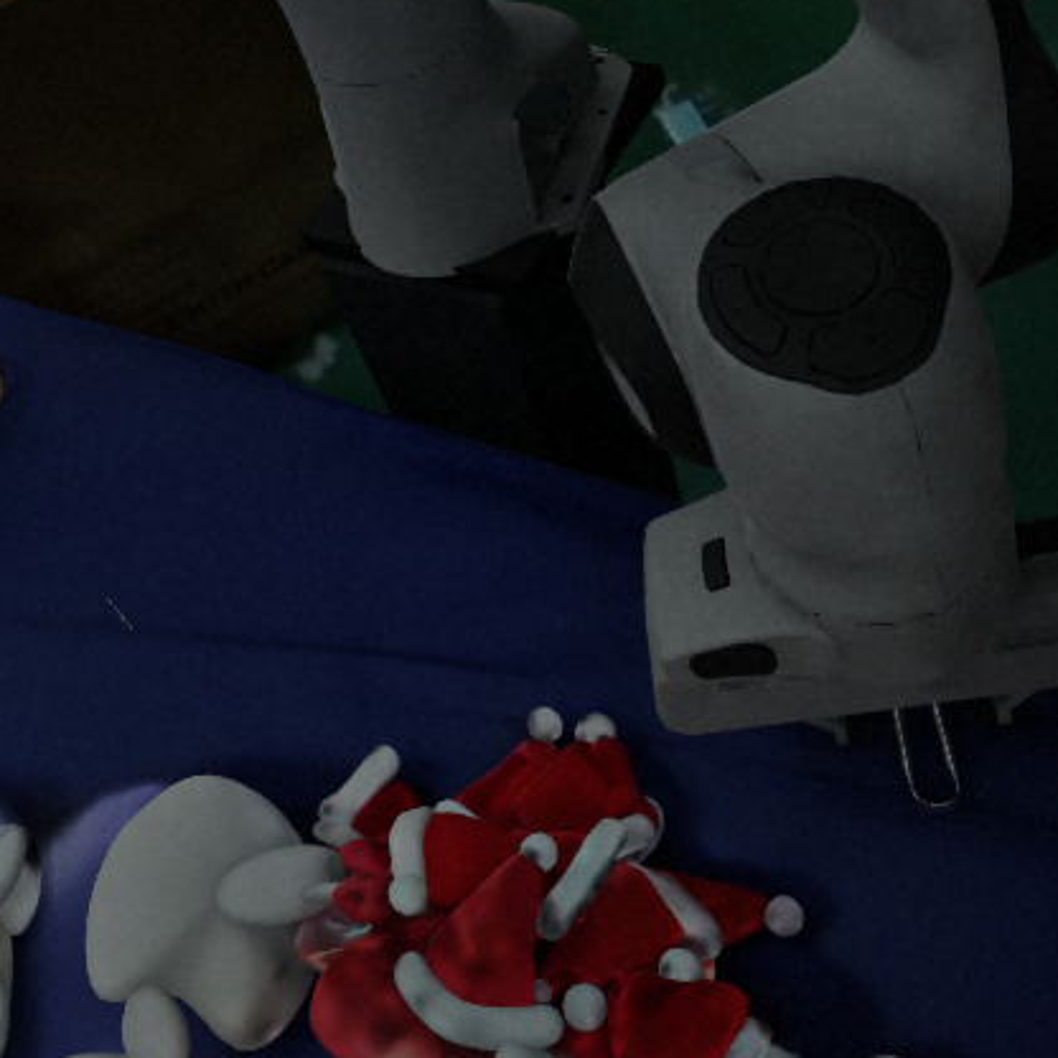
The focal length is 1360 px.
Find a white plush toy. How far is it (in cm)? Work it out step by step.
Position in the image: (194, 868)
Edges: (180, 996), (256, 791)
Span in pixels = √((256 - 180)² + (996 - 791)²) = 219 px
Actual span ≈ 10.0 cm
Depth = focal length · actual span / span in pixels = 1360 · 10.0 / 219 = 62.1 cm
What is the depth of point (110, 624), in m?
0.773
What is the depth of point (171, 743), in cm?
71.1
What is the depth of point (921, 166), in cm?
44.7
